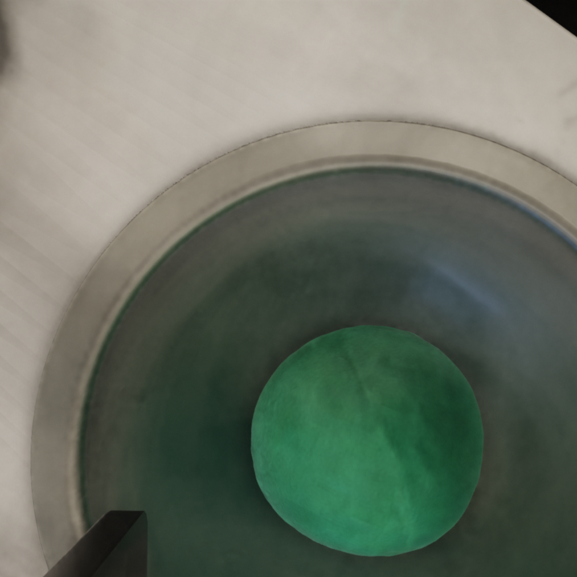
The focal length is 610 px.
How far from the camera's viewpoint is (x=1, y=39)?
0.486ft

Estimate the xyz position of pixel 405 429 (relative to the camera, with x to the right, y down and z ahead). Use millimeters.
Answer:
(28, 34, 146)

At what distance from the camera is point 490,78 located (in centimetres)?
14.8

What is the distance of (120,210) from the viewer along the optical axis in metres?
0.15

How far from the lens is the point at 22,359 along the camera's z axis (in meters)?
0.15

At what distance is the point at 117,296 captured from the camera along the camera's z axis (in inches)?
5.77

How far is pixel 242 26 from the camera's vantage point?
148mm

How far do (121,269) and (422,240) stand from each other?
0.09m

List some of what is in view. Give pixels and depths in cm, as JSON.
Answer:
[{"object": "green round toy", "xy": [328, 427], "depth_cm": 14.7}]

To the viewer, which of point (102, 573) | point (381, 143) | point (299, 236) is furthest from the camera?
point (299, 236)

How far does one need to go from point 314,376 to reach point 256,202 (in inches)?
1.86

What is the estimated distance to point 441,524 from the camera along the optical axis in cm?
15.4

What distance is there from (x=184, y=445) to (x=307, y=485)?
5.7 cm

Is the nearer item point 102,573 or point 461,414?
point 102,573

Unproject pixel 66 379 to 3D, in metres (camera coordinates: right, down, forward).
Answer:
(-0.053, 0.022, 0.147)

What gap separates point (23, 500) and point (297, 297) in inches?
3.84

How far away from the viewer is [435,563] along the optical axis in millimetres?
193

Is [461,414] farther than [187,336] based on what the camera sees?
No
